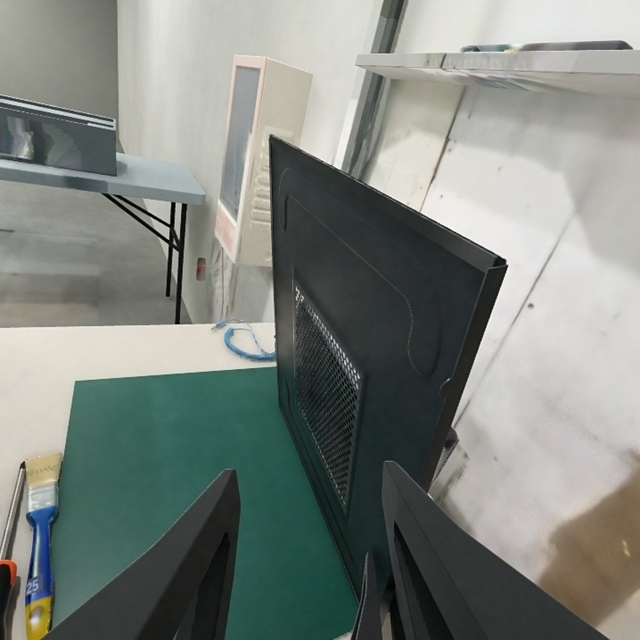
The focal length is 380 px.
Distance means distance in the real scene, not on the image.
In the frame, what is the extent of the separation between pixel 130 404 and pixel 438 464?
0.413m

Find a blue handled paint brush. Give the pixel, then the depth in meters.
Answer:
(36, 471), 0.406 meters

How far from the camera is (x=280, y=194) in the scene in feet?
1.263

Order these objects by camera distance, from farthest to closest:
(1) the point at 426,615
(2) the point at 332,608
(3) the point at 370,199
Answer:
(2) the point at 332,608
(3) the point at 370,199
(1) the point at 426,615

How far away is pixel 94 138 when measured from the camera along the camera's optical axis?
4.713ft

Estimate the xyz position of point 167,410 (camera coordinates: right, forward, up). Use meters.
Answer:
(-0.214, 0.533, -0.127)

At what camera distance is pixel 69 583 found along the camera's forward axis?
0.334 metres

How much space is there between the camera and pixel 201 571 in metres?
0.071

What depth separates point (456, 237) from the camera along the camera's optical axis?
15.7cm

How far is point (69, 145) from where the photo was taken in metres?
1.417

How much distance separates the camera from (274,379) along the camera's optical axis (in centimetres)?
64.9

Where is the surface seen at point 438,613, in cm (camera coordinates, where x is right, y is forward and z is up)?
(2.5, 8.0, -6.3)

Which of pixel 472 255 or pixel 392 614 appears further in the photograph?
pixel 392 614

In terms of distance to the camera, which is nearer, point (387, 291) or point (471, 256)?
point (471, 256)

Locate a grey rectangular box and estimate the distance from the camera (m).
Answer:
(43, 135), 1.373 m

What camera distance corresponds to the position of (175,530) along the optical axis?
2.82 inches

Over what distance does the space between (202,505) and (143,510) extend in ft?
1.307

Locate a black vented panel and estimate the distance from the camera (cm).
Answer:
(379, 300), 23.2 cm

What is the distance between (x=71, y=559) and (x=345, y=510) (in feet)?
0.844

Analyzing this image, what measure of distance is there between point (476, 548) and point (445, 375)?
0.408ft
